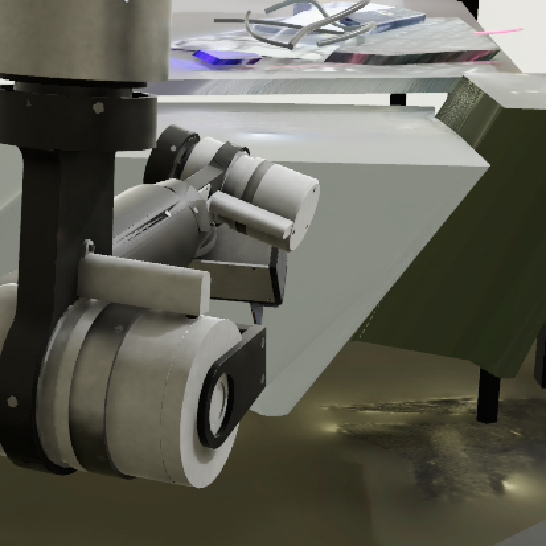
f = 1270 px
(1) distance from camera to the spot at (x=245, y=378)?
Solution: 0.60 metres
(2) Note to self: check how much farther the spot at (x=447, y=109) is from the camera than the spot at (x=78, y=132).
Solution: 0.85 metres
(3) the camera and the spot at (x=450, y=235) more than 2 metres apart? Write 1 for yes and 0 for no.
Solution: 0
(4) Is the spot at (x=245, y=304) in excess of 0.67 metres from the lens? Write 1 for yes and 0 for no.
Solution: 1
